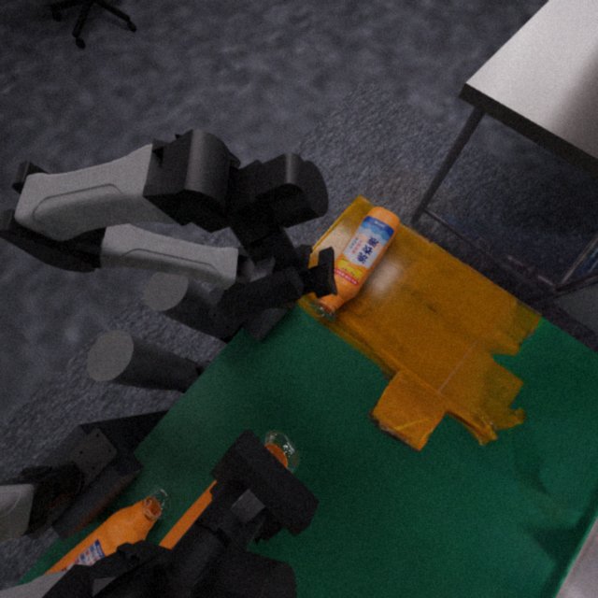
the yellow sheet near <432, 339> z-depth:
0.694 metres.
viewer distance to point <8, 485>:
0.443 metres.
nearer to lens (point <585, 167> / point <402, 324>):
Point <402, 324>.
